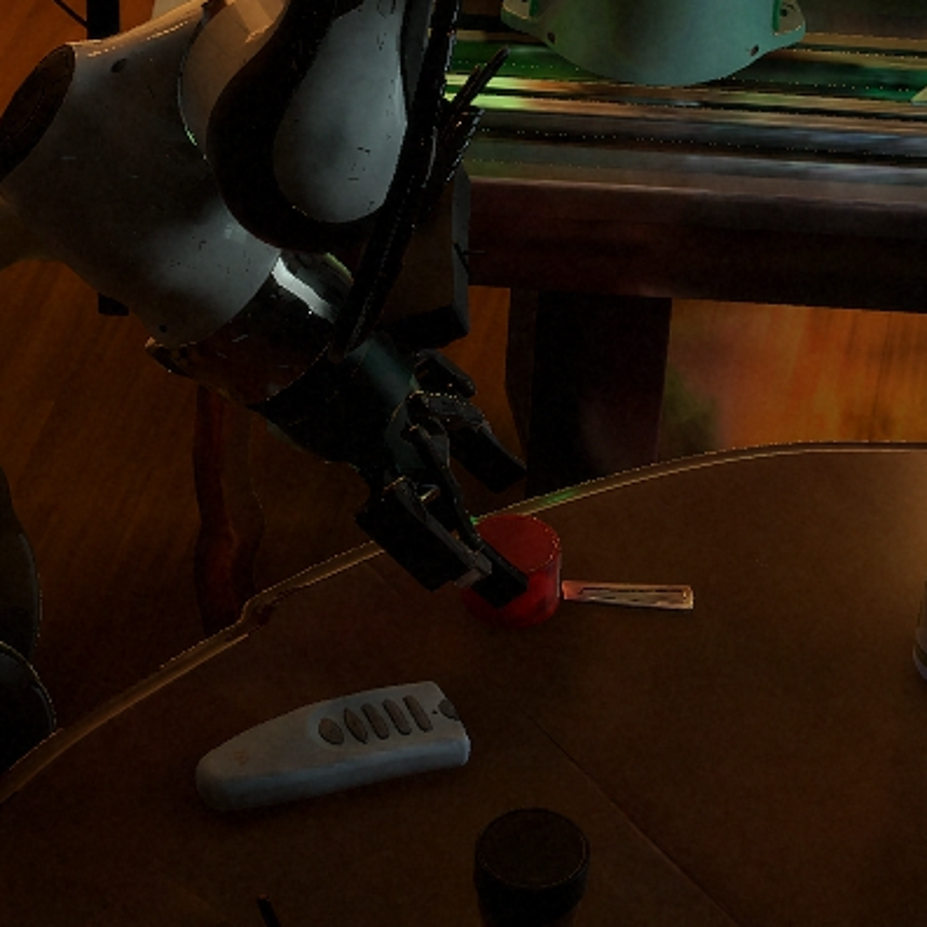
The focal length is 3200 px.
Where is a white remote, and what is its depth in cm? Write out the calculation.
Location: (342, 754)
Endpoints: (196, 774), (460, 718)
Span in pixels = √((460 − 196)² + (774 − 718)²) = 270 px
Real span ≈ 13.1 cm
Depth = focal length × real span / span in pixels = 3200 × 13.1 / 270 = 155.3 cm
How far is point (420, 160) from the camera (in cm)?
137.2
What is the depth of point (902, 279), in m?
2.005
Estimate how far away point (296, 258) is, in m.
1.514
